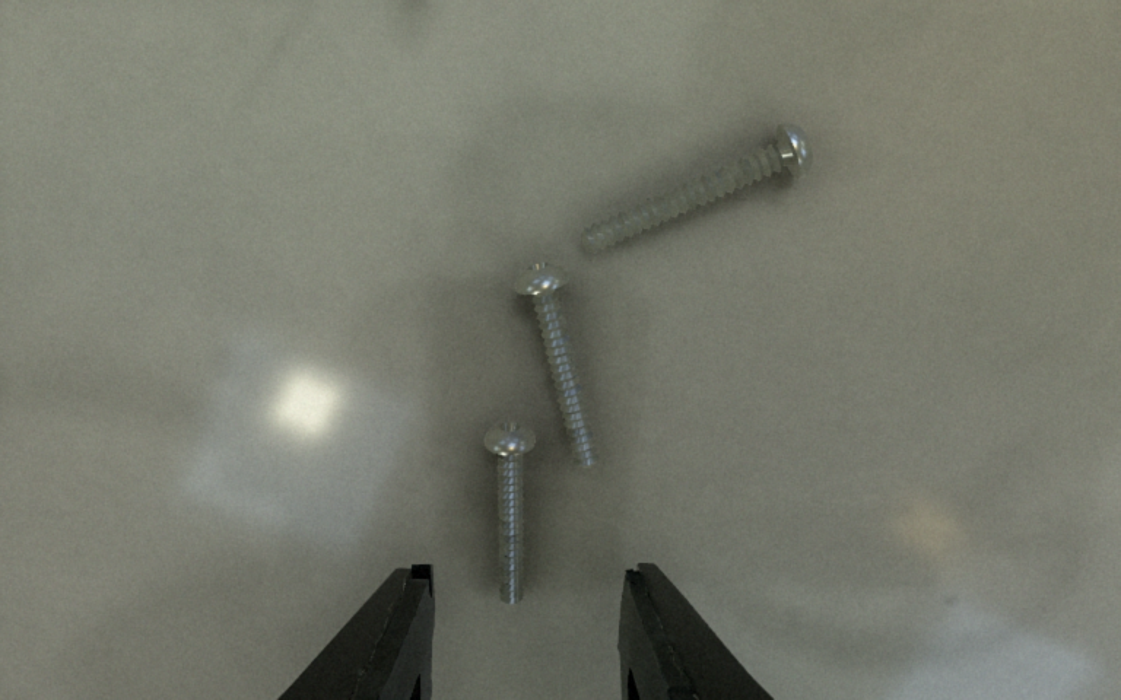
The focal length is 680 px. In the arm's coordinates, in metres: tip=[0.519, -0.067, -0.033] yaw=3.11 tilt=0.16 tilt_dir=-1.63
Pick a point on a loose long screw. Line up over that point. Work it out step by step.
Loose long screw: pixel (511, 484)
Spot straight below the gripper: (528, 527)
Error right in the picture ≈ -0.002 m
Error up in the picture ≈ 0.011 m
Picture right, in the arm's axes = (cos(yaw), sin(yaw)) = (cos(3.11), sin(3.11)) = (-1.000, 0.032)
Picture up, in the arm's axes = (-sin(yaw), cos(yaw)) = (-0.032, -1.000)
Move = error right × picture right + error up × picture up = -0.002 × (-1.000, 0.032) + 0.011 × (-0.032, -1.000) = (0.002, -0.011) m
Goal = tip + move = (0.519, -0.067) + (0.002, -0.011) = (0.521, -0.078) m
Length of the move = √(0.002² + (-0.011)²) = 0.011 m
Lined up before moving (within 0.02 m)? 0.011 < 0.02, so yes
